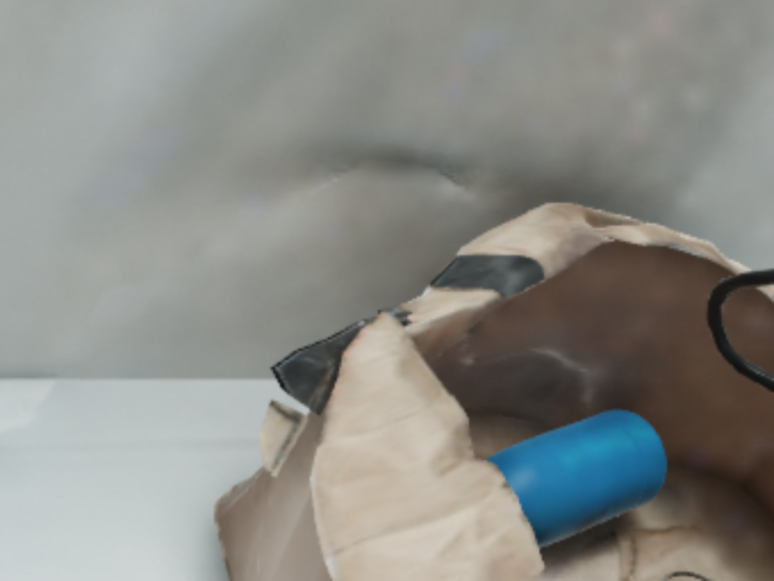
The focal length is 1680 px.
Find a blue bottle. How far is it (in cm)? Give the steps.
Pixel: (561, 461)
Edge pixels: (563, 426), (604, 521)
Apparent span = √((604 - 563)² + (521 - 426)²) = 103 px
True span ≈ 3.3 cm
Distance from the camera = focal length × true span / apparent span = 1680 × 3.3 / 103 = 53.8 cm
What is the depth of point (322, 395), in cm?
45.3
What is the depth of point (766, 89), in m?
0.57
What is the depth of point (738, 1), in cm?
53.5
